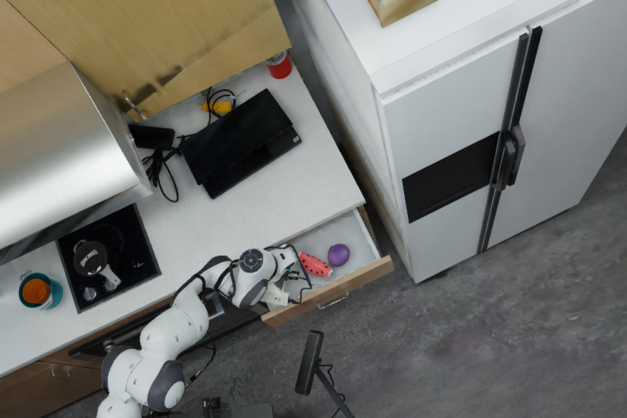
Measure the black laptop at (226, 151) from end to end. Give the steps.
Actual span: about 35.4 cm
Endpoints: (192, 174), (285, 114)
Span in pixels = sqrt((285 - 192)^2 + (174 - 114)^2) = 111 px
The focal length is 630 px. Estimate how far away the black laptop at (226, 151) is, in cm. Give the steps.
Distance = focal length * actual span / span in pixels = 630 * 35.4 / 111 = 200.9 cm
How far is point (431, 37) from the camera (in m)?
1.167
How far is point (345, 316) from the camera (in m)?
2.796
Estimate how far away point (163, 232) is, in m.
2.066
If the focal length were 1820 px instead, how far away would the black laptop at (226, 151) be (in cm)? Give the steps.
Distance = focal length * actual span / span in pixels = 1820 * 35.4 / 111 = 580.4 cm
